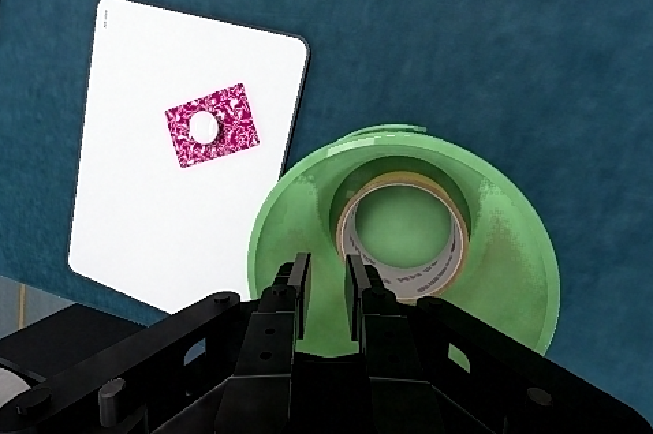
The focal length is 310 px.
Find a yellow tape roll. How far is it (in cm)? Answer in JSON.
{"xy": [448, 258], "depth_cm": 22.6}
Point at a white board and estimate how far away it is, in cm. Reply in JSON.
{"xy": [145, 217], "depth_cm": 31.7}
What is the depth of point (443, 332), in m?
0.095
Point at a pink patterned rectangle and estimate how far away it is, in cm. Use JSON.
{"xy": [234, 107], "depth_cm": 27.6}
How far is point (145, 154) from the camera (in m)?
0.307
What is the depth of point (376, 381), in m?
0.062
